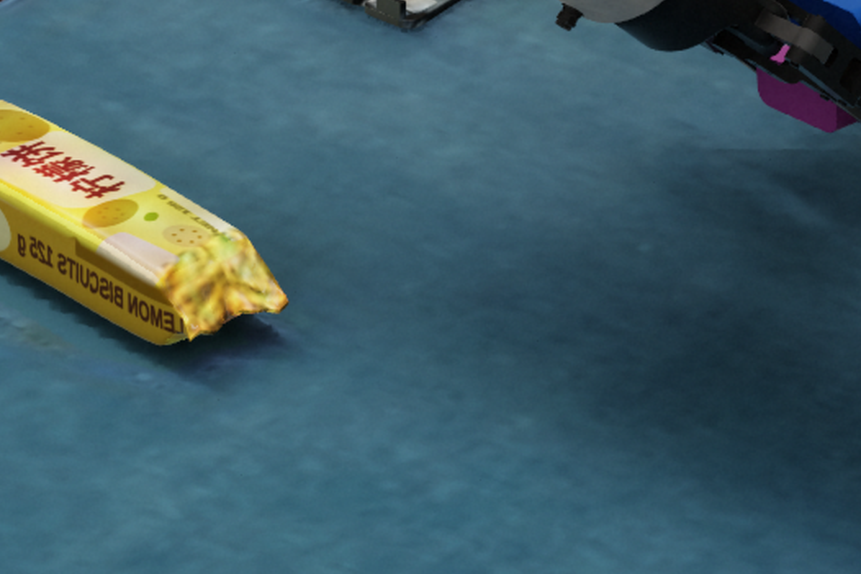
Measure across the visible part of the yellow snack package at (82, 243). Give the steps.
True span ≈ 6.9 cm
Opposite edges: (56, 289), (128, 163)
Span in the image = √((128 - 56)² + (289 - 163)²) = 145 px
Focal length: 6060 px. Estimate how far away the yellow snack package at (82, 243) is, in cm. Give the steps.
Distance = focal length · true span / span in the image = 6060 · 6.9 / 145 = 288.4 cm
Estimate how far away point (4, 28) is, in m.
3.089
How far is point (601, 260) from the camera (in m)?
2.927
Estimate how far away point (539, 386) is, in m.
2.835
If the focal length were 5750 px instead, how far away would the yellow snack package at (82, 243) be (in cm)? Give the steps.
Distance = focal length · true span / span in the image = 5750 · 6.9 / 145 = 273.6 cm
